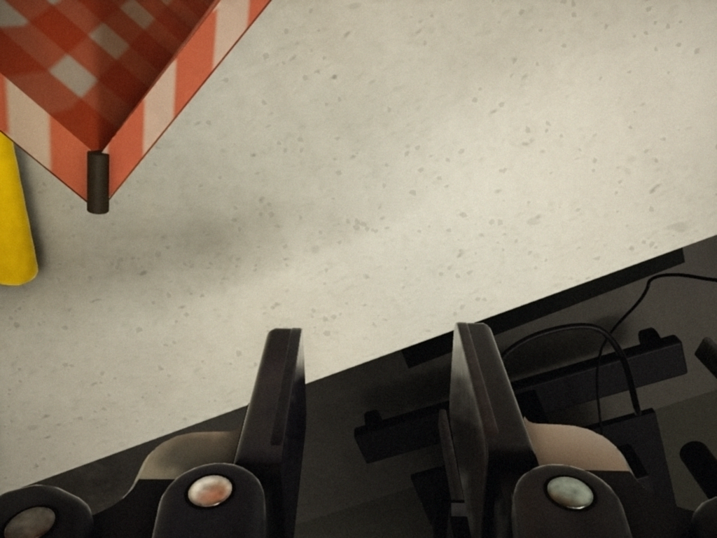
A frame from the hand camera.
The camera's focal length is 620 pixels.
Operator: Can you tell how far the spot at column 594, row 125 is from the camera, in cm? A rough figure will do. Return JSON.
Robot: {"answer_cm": 16}
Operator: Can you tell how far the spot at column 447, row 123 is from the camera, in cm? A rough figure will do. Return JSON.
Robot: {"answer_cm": 16}
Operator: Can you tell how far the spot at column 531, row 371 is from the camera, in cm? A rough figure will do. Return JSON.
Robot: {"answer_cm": 122}
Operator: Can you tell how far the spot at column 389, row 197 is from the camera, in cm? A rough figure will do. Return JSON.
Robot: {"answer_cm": 17}
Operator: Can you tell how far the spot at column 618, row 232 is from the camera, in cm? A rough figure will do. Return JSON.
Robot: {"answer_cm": 17}
